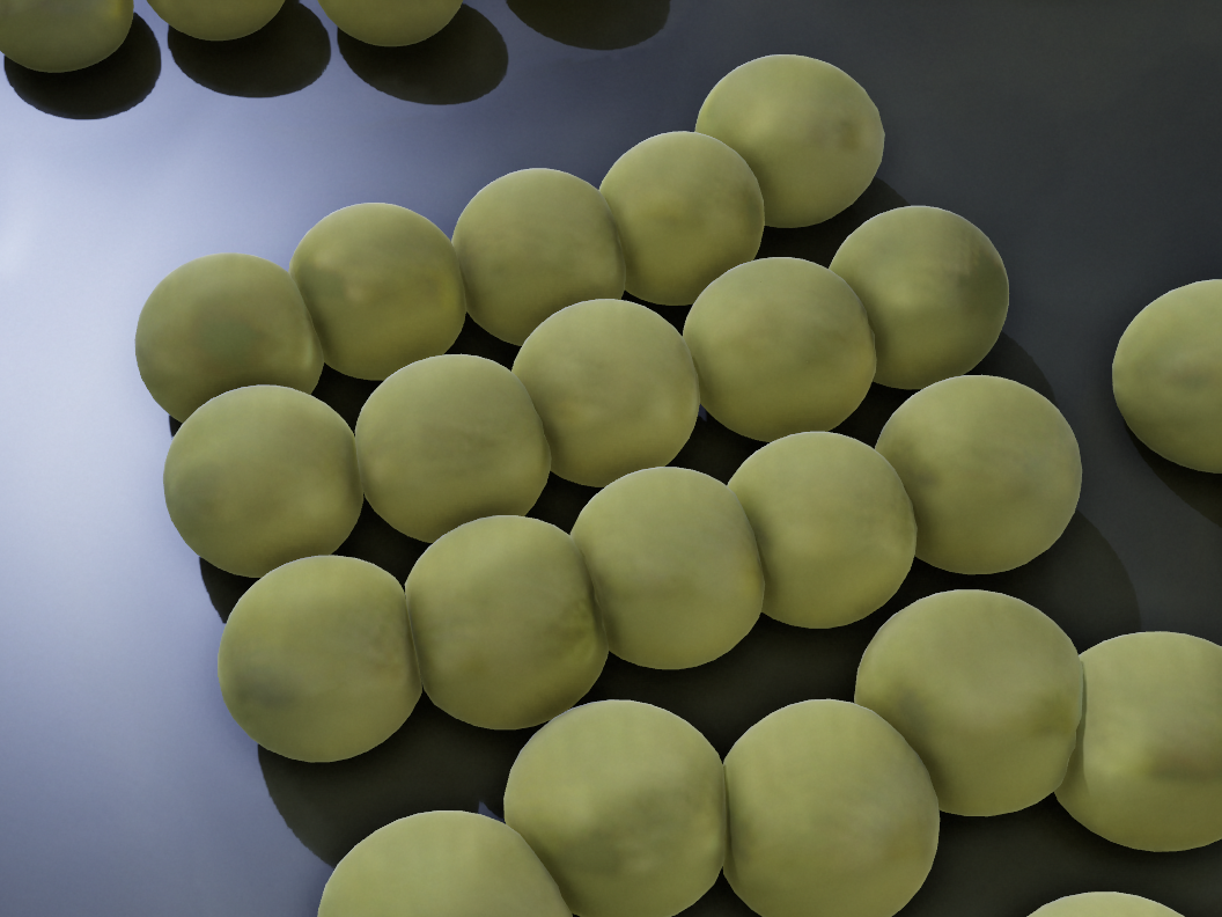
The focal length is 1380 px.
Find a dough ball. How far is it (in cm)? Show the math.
Location: (1169, 778)
Opposite edges: (1153, 850), (1191, 635)
Size in pixels = sqrt((1191 - 1153)^2 + (850 - 635)^2) = 218 px
Actual size ≈ 3.0 cm
Distance from the camera = focal length * actual size / size in pixels = 1380 * 3.0 / 218 = 19.0 cm
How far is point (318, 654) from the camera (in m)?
0.193
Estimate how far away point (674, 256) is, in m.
0.239
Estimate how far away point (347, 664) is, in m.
0.194
